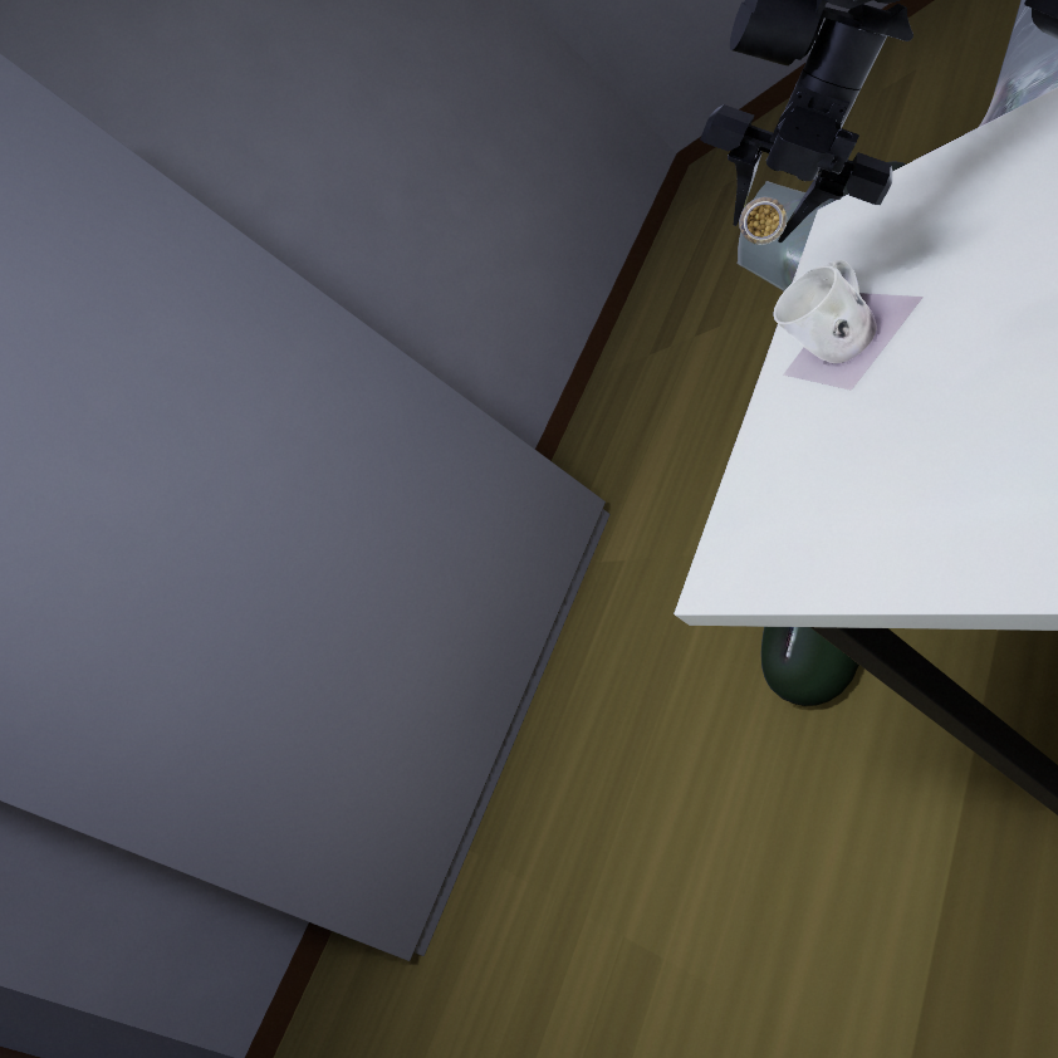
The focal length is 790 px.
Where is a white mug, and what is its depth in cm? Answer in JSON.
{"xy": [831, 332], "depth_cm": 82.2}
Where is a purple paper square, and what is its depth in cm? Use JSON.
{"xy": [817, 368], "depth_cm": 88.8}
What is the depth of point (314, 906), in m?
1.928
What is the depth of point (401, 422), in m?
2.204
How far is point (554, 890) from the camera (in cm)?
181.8
